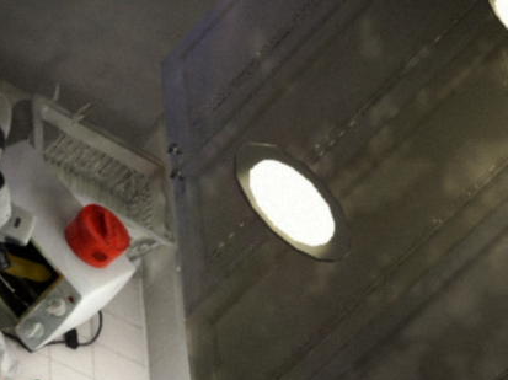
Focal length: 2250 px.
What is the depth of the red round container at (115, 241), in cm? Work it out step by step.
Actual span ~ 11.8 cm
Edges: (75, 215), (117, 257)
Span in pixels = sqrt((117 - 75)**2 + (257 - 215)**2) = 59 px
Depth = focal length * actual span / span in pixels = 2250 * 11.8 / 59 = 450.0 cm
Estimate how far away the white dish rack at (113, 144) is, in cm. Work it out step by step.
Actual span ~ 39.8 cm
Edges: (60, 104), (167, 247)
Span in pixels = sqrt((167 - 60)**2 + (247 - 104)**2) = 179 px
Depth = focal length * actual span / span in pixels = 2250 * 39.8 / 179 = 500.3 cm
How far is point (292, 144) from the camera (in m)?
3.975
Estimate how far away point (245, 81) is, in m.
4.223
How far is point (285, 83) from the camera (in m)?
4.097
